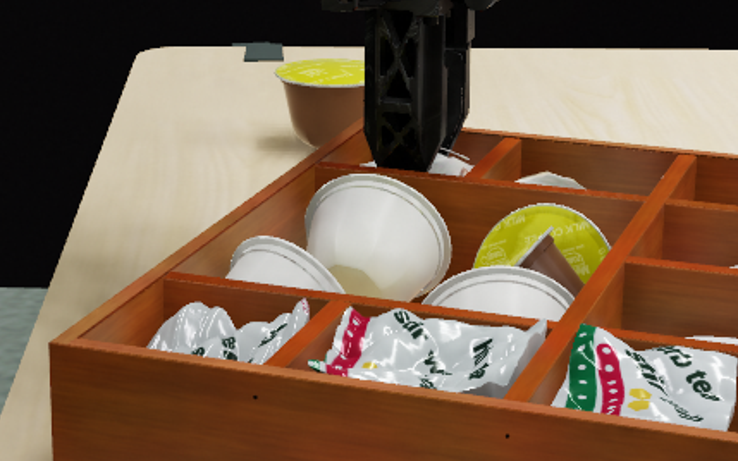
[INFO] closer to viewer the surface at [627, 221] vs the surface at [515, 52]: The surface at [627, 221]
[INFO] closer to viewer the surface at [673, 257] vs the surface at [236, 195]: The surface at [673, 257]
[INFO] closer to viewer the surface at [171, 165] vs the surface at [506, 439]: The surface at [506, 439]
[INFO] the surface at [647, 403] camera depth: 51.0 cm
